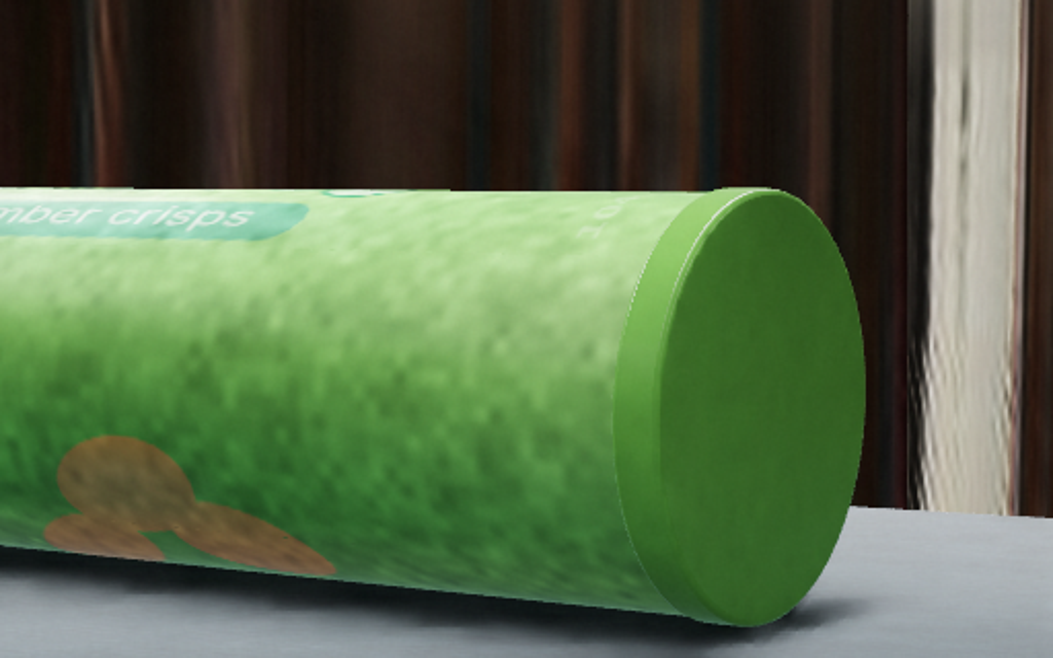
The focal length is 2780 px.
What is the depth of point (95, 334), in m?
0.452
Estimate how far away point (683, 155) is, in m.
1.083
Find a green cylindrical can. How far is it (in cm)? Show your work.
Location: (451, 352)
Opposite edges: (334, 579), (351, 191)
Span in pixels = sqrt((351 - 334)^2 + (579 - 191)^2) = 388 px
Real span: about 6.2 cm
Depth = focal length * real span / span in pixels = 2780 * 6.2 / 388 = 44.4 cm
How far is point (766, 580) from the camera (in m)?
0.420
